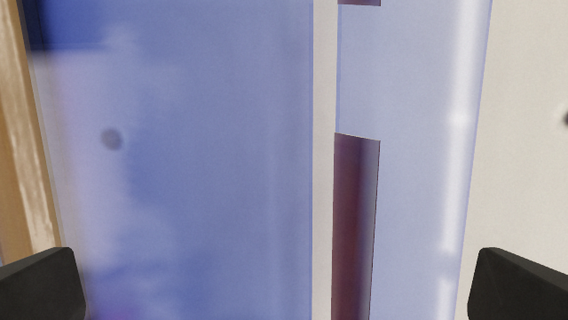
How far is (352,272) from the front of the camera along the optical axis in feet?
0.30

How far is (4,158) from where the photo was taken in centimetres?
19.2

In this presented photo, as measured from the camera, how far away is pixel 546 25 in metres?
0.17

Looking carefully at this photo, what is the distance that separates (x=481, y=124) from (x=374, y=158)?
11.6 centimetres

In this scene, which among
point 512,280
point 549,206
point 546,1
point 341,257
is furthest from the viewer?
point 549,206

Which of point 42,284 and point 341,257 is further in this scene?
point 341,257

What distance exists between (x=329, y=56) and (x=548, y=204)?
112 millimetres

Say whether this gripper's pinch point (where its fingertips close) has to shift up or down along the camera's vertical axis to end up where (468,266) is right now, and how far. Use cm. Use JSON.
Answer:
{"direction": "down", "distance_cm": 2.7}

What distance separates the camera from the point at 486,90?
0.17 meters

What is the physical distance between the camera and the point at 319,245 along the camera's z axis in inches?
7.84

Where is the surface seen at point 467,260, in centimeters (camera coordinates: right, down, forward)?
(8.2, 4.5, 19.7)

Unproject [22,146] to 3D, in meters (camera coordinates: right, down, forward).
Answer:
(-0.113, -0.006, 0.189)

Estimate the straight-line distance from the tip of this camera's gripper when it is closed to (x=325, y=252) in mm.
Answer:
128

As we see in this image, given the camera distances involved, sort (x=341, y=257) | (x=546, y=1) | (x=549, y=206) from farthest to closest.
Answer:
(x=549, y=206) → (x=546, y=1) → (x=341, y=257)

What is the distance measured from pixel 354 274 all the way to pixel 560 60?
0.442ft

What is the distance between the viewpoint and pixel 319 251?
20.0cm

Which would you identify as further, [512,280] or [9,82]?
[9,82]

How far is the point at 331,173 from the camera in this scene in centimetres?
18.8

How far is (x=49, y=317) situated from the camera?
66 millimetres

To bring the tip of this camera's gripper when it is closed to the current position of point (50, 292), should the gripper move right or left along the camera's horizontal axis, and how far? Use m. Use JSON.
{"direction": "left", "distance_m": 0.034}

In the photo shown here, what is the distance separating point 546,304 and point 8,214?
0.21m

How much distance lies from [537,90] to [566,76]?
1.2cm

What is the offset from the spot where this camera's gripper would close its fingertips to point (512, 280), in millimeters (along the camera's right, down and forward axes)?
(34, -3, -14)

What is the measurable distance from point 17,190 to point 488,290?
0.648ft

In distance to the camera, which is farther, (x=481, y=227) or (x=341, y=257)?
(x=481, y=227)

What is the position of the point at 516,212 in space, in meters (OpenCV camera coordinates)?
(0.100, 0.022, 0.188)

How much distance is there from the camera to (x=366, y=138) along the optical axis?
8.2 cm
